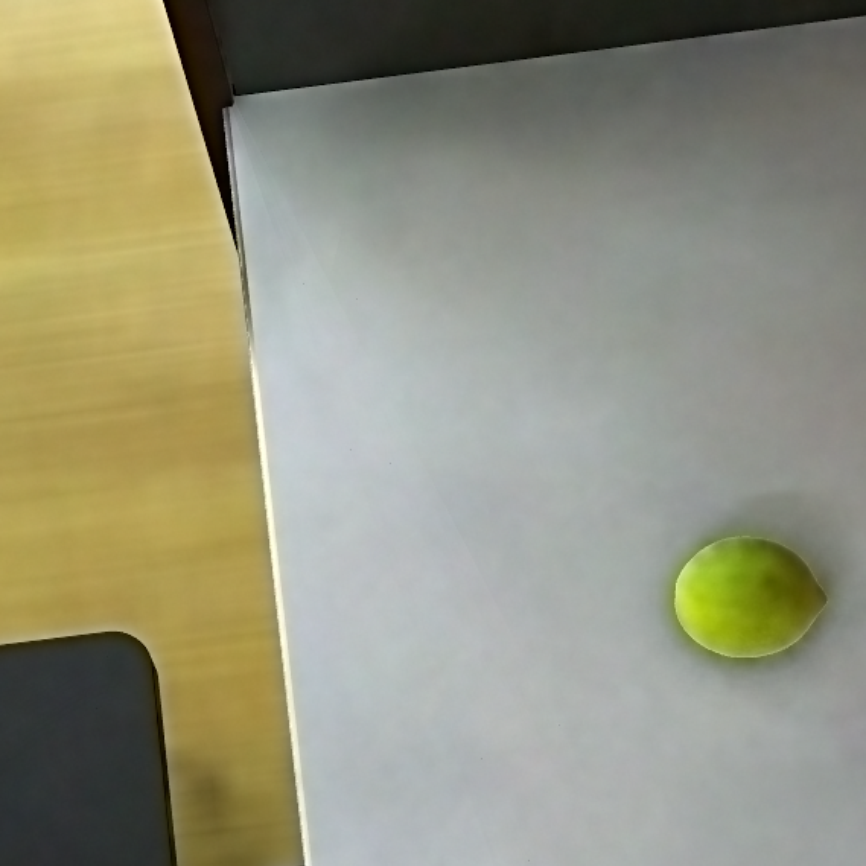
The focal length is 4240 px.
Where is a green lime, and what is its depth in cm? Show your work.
Position in the image: (781, 592)
Opposite edges: (700, 644), (793, 551)
Size in pixels = sqrt((793 - 700)^2 + (644 - 551)^2) = 132 px
Physical size ≈ 5.9 cm
Depth = focal length * physical size / size in pixels = 4240 * 5.9 / 132 = 189.5 cm
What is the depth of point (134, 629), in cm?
282.2
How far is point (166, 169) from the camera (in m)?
2.899
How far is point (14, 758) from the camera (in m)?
1.974
